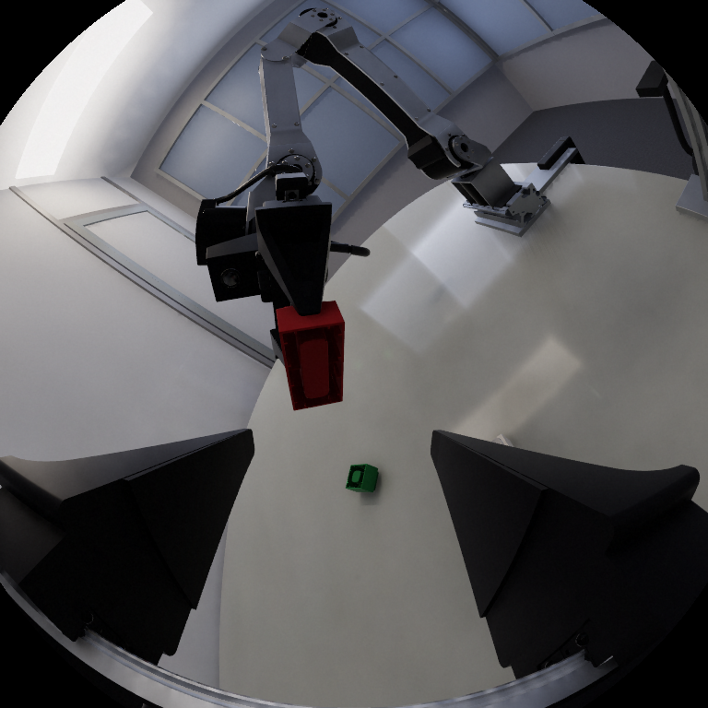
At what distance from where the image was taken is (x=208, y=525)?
6.1 cm

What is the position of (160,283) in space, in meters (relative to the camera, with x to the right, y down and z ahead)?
(-0.971, -0.355, 1.207)

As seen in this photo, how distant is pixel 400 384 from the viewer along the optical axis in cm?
40.1

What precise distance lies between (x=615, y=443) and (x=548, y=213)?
1.058ft

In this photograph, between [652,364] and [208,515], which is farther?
[652,364]

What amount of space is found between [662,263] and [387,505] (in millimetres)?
388

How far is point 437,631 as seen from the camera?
0.160 metres

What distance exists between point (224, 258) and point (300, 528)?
40.0cm

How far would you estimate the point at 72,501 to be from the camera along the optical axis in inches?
0.96

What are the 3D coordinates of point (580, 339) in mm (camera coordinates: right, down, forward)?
(208, -13, 210)

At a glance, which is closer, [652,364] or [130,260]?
[652,364]

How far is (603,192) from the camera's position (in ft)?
0.771

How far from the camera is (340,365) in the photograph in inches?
6.31

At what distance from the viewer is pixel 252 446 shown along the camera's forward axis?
9.8 centimetres

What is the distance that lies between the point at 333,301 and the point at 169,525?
0.125m

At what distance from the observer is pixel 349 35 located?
20.9cm

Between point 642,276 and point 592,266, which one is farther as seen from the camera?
point 592,266

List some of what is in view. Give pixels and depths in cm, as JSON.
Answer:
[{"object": "small green toy brick", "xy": [364, 477], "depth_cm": 32.0}, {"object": "red toy brick", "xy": [321, 367], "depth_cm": 15.5}]
